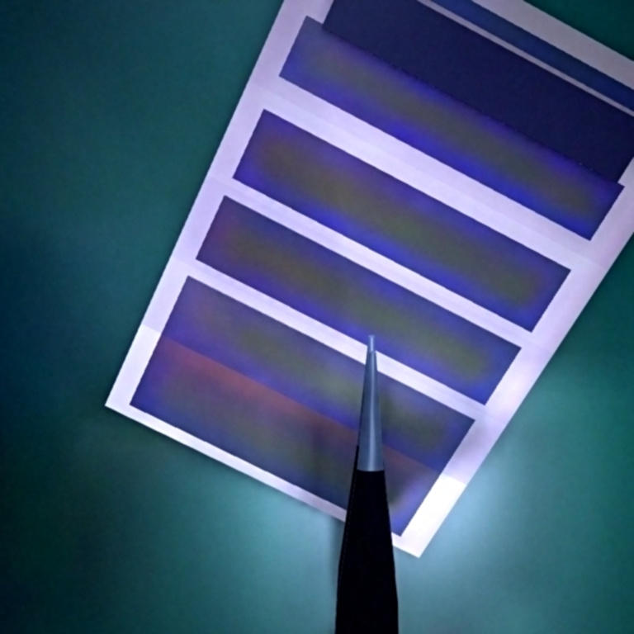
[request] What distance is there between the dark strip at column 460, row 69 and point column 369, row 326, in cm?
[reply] 4.6
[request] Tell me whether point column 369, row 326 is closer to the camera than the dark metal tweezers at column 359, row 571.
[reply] No.
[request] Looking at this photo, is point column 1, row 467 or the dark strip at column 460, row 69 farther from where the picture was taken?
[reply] point column 1, row 467
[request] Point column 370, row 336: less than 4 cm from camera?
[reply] No.
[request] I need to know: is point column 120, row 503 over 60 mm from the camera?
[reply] Yes.
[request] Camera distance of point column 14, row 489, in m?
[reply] 0.136
